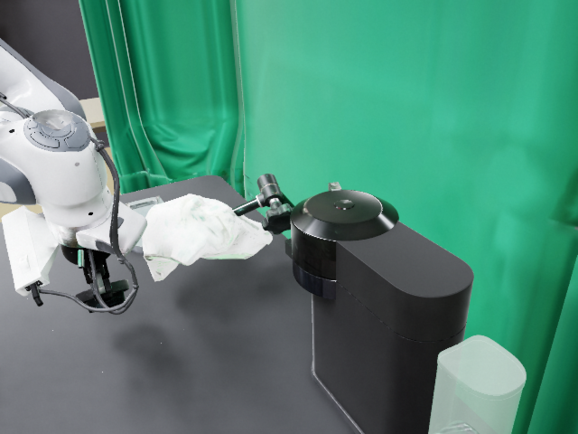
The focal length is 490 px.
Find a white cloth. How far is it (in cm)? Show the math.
Pixel: (203, 225)
Endpoints: (142, 245), (248, 218)
Span in the image = √((248 − 142)² + (245 − 218)²) = 109 px
Physical span ≈ 20.5 cm
Depth = focal length × physical span / span in the image = 490 × 20.5 / 109 = 92.2 cm
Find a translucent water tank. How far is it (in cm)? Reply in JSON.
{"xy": [470, 391], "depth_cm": 48.6}
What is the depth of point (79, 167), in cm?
57.6
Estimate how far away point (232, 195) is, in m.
1.442
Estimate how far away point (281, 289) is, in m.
1.025
